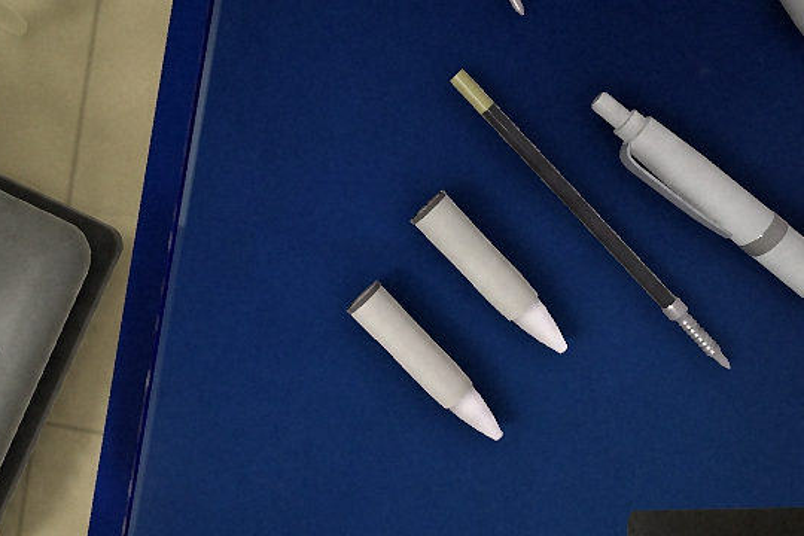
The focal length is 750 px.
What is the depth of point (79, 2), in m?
0.915
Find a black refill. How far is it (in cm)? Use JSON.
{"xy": [660, 294], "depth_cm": 20.1}
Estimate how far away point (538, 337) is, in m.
0.199
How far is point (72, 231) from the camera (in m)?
0.777
